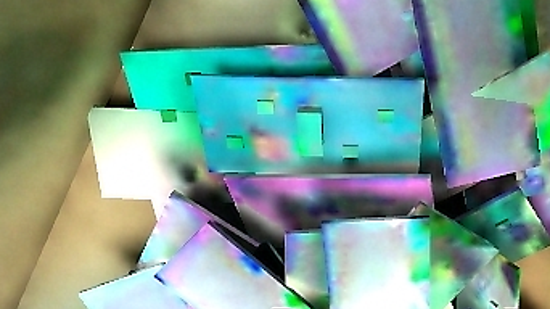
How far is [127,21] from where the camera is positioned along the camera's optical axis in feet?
0.484

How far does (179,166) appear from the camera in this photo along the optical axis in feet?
0.531

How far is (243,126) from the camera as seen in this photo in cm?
14.3

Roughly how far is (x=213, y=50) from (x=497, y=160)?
8.1 cm

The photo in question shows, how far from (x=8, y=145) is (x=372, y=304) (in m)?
0.090

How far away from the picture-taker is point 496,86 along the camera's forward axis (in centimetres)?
13.1

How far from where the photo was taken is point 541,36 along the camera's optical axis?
0.138 m

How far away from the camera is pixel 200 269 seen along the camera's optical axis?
151mm

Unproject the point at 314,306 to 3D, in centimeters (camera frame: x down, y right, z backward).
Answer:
(4.4, 1.2, -15.0)

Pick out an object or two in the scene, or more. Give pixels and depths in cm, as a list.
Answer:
- loose board (377, 276): 13.3 cm

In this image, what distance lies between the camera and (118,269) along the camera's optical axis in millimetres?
192

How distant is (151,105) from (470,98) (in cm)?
8.6

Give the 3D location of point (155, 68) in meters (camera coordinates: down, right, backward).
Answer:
(-0.022, -0.029, -0.152)

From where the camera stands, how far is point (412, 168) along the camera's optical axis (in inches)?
5.50
